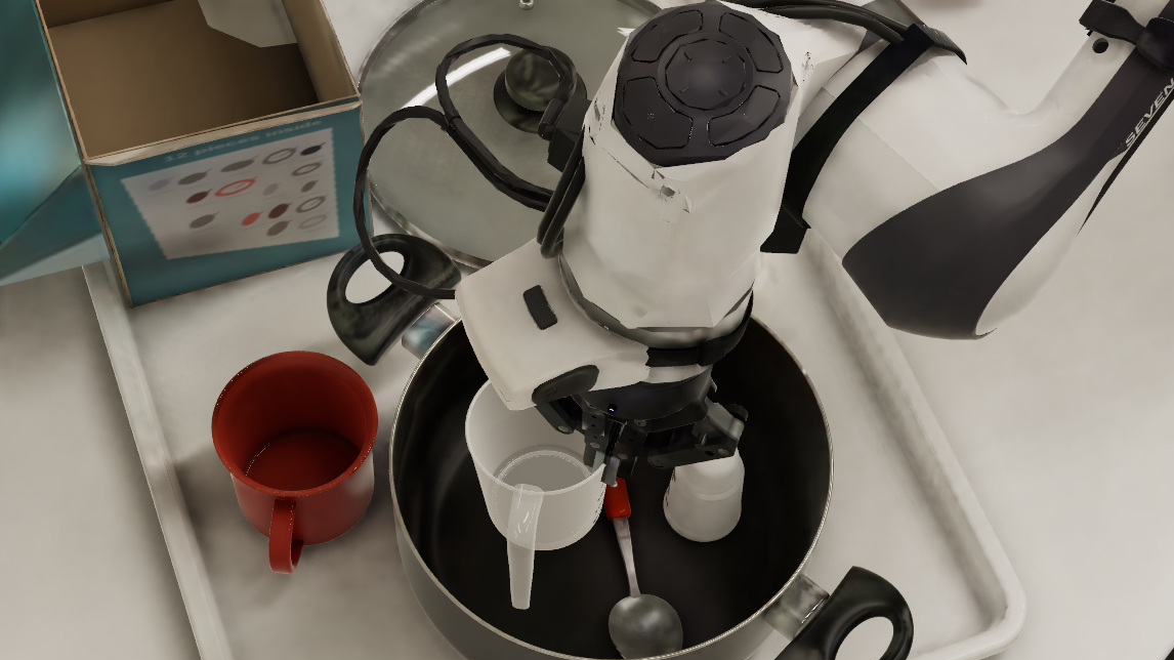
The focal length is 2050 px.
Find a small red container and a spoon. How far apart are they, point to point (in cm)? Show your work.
Small red container: pixel (300, 406), depth: about 120.0 cm
Spoon: pixel (641, 632), depth: about 116.8 cm
Difference in the image plane: about 23.8 cm
Depth difference = 120.0 - 116.8 = 3.2 cm
Straight-line distance = sqrt(difference in the image plane^2 + depth difference^2) = sqrt(23.8^2 + 3.2^2) = 24.0 cm
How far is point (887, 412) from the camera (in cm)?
125.8
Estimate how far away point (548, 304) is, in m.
0.905
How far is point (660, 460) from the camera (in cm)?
105.1
